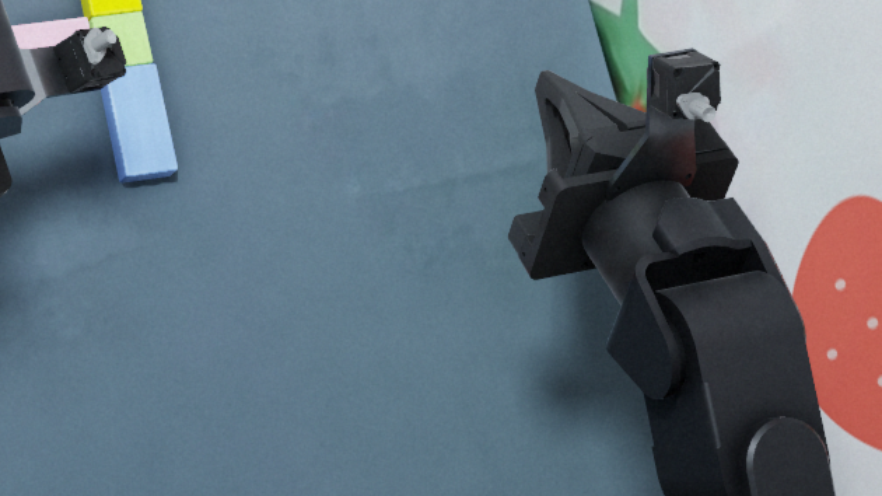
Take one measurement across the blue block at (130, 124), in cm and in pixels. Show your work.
Physical size ≈ 3.2 cm
Edge pixels: (109, 129), (166, 117)
Size in pixels = √((166 - 109)² + (129 - 117)²) = 58 px
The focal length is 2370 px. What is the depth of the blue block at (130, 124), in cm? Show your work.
Depth = focal length × physical size / size in pixels = 2370 × 3.2 / 58 = 130.8 cm
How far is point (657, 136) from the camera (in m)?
1.116
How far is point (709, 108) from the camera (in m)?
1.081
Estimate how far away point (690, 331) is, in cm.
107.1
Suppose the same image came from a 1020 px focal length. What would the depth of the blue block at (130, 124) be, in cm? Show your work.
Depth = focal length × physical size / size in pixels = 1020 × 3.2 / 58 = 56.3 cm
